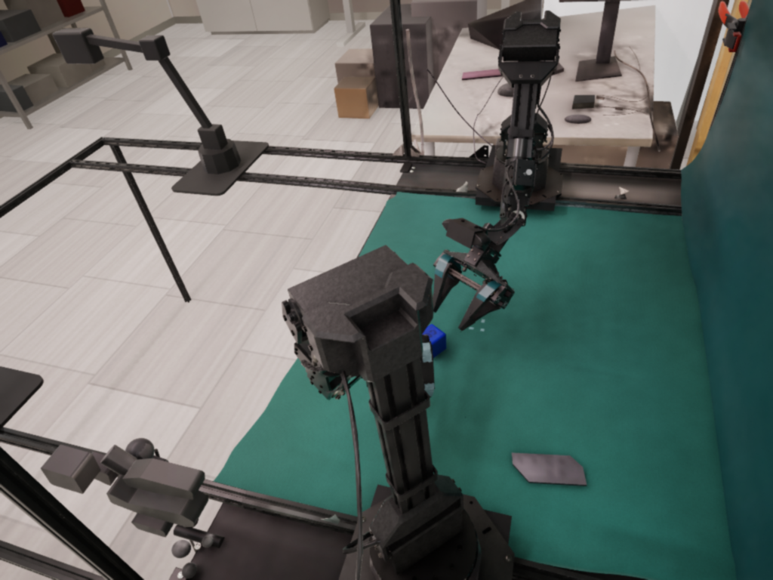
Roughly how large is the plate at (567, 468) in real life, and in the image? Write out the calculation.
Real size ~ 9.8 cm
Opposite edges: (514, 467), (584, 471)
Size in the image = sqrt((584 - 514)**2 + (471 - 467)**2) = 70 px
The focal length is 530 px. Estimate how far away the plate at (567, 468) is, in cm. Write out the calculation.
Depth = focal length * real size / size in the image = 530 * 9.8 / 70 = 74.2 cm
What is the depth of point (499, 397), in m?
0.875
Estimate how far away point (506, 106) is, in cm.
199.2
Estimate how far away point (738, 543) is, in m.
0.659
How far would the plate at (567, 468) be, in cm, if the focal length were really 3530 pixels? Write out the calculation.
Depth = focal length * real size / size in the image = 3530 * 9.8 / 70 = 494.2 cm
